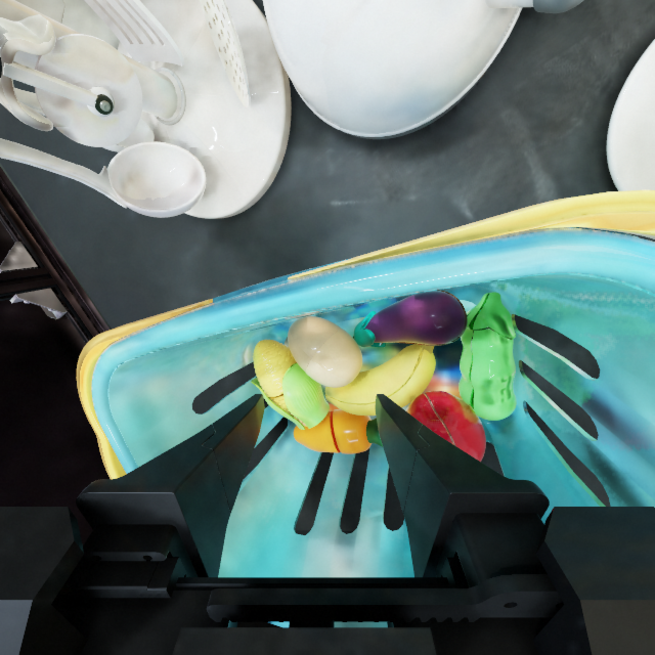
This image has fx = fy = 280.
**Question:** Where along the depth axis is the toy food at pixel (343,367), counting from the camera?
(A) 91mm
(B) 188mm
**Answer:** B

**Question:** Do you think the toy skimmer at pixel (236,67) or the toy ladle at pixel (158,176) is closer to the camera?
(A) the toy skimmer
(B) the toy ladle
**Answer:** A

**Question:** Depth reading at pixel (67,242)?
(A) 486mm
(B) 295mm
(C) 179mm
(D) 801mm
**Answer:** B

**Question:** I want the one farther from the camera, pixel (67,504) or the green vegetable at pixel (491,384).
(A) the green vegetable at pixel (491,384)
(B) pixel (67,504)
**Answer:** B

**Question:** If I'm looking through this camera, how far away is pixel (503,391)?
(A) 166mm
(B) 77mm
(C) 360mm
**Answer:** A

